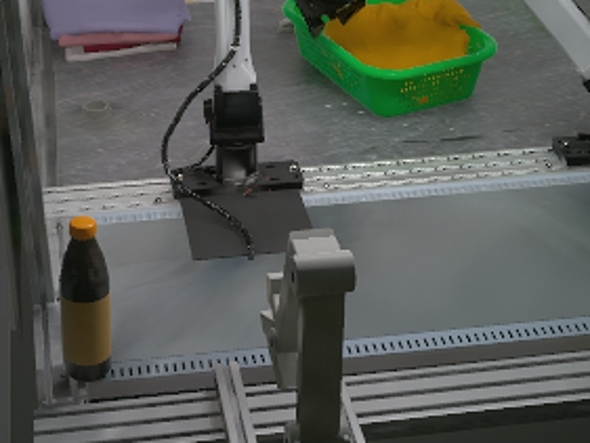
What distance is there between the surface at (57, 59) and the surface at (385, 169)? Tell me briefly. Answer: Estimated: 71 cm.
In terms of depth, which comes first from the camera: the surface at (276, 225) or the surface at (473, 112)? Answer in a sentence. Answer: The surface at (276, 225) is closer to the camera.
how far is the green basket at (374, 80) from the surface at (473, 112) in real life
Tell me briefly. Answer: approx 19 cm
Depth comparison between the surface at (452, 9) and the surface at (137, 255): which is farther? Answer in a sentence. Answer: That's the surface at (452, 9).
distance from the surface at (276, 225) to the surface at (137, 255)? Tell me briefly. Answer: Roughly 21 cm.
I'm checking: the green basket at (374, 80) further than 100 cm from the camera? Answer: yes
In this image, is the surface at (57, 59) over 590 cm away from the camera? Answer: no
